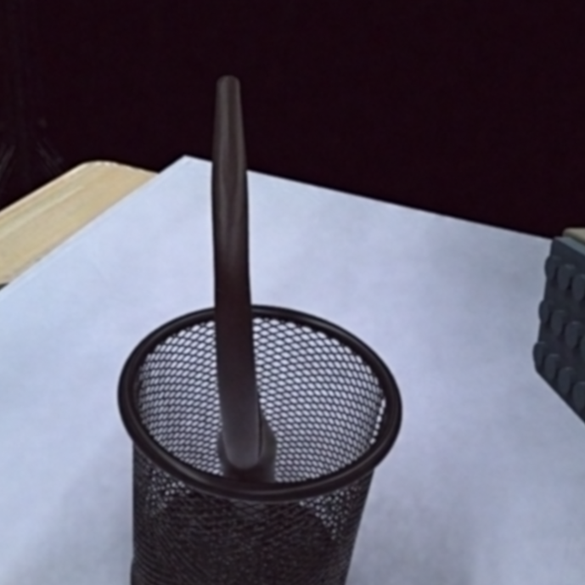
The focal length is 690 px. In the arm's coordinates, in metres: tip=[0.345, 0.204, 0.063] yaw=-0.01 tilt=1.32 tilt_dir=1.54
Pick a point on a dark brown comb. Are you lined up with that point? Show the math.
Dark brown comb: pixel (254, 435)
Spot straight below the gripper: (253, 327)
Error right in the picture ~ 0.003 m
Error up in the picture ~ 0.009 m, after correcting for the viewing angle (in raw pixels, the point is below the landing spot)
Picture right, in the arm's axes = (cos(yaw), sin(yaw)) = (cos(-0.01), sin(-0.01)) = (1.000, -0.010)
Picture up, in the arm's axes = (-sin(yaw), cos(yaw)) = (0.010, 1.000)
Move = error right * picture right + error up * picture up = 0.003 * (1.000, -0.010) + 0.009 * (0.010, 1.000) = (0.003, 0.009) m
Goal = tip + move = (0.345, 0.204) + (0.003, 0.009) = (0.348, 0.213) m
Length of the move = sqrt(0.003**2 + 0.009**2) = 0.009 m
Lined up (within 0.02 m)? 0.009 < 0.02, so yes
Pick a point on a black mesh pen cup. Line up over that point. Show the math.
Black mesh pen cup: pixel (280, 557)
Spot straight below the gripper: (253, 327)
Error right in the picture ~ 0.026 m
Error up in the picture ~ 0.089 m, after correcting for the viewing angle (in raw pixels, the point is below the landing spot)
Picture right, in the arm's axes = (cos(yaw), sin(yaw)) = (cos(-0.01), sin(-0.01)) = (1.000, -0.010)
Picture up, in the arm's axes = (-sin(yaw), cos(yaw)) = (0.010, 1.000)
Move = error right * picture right + error up * picture up = 0.026 * (1.000, -0.010) + 0.089 * (0.010, 1.000) = (0.027, 0.089) m
Goal = tip + move = (0.345, 0.204) + (0.027, 0.089) = (0.372, 0.293) m
Length of the move = sqrt(0.027**2 + 0.089**2) = 0.093 m
Lined up to begin with (within 0.02 m)? 0.093 >= 0.02, so no
